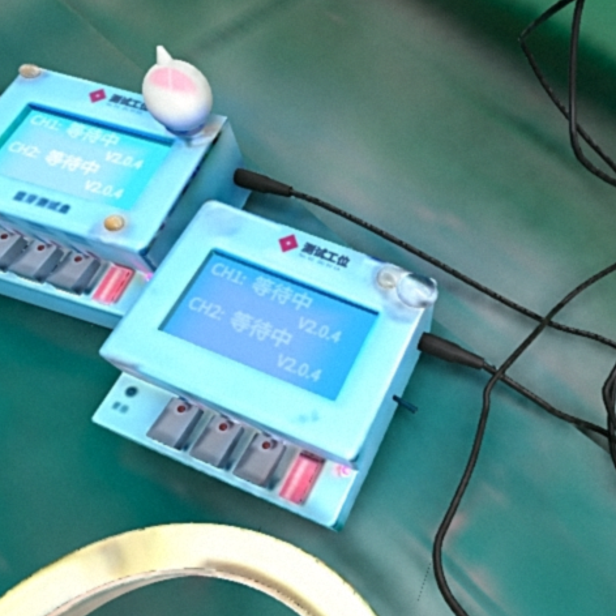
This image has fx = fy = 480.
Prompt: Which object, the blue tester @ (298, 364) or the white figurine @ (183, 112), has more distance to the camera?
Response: white figurine

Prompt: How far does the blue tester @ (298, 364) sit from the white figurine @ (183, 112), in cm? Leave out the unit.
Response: 10.9

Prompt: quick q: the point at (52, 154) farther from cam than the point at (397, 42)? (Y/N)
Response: N

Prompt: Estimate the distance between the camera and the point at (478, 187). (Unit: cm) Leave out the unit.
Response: 28.1

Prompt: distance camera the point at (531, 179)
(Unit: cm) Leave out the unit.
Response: 27.8

